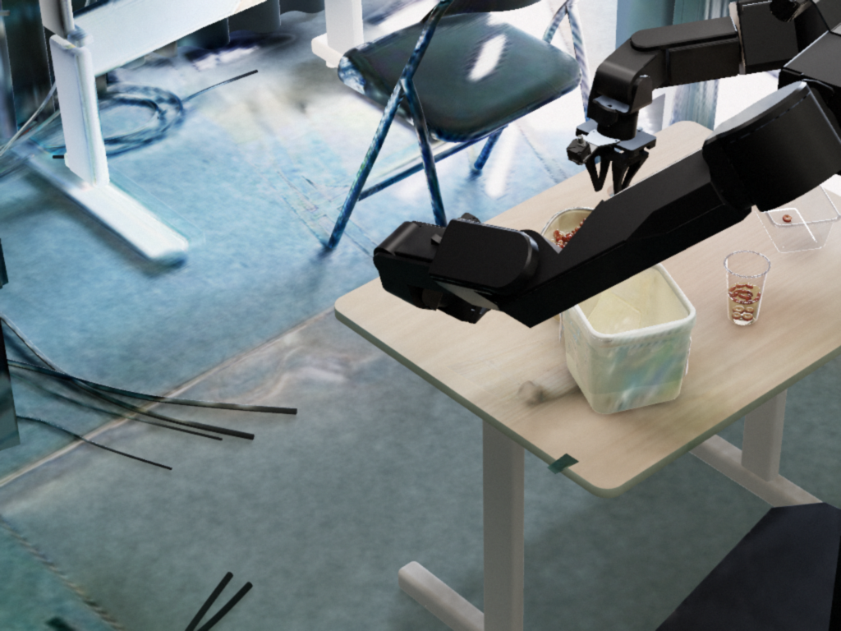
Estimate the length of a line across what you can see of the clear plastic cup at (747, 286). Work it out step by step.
True size: about 11.1 cm
Endpoints: (747, 250), (747, 325)
Apparent size = 325 - 250 = 75 px
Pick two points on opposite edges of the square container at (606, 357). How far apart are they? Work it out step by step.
True size: about 18.5 cm
Endpoints: (561, 347), (685, 375)
Apparent size = sqrt((685 - 561)^2 + (375 - 347)^2) = 127 px
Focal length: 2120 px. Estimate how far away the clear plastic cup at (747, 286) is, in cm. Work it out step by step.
Depth = focal length * true size / apparent size = 2120 * 11.1 / 75 = 313.8 cm
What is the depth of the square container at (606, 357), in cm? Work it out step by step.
Depth = focal length * true size / apparent size = 2120 * 18.5 / 127 = 308.8 cm
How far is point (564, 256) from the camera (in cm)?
254.4
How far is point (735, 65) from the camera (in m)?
3.021
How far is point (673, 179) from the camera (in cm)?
247.2
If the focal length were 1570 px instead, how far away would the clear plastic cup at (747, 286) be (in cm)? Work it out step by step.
Depth = focal length * true size / apparent size = 1570 * 11.1 / 75 = 232.4 cm
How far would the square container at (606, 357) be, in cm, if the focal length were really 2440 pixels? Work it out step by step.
Depth = focal length * true size / apparent size = 2440 * 18.5 / 127 = 355.4 cm
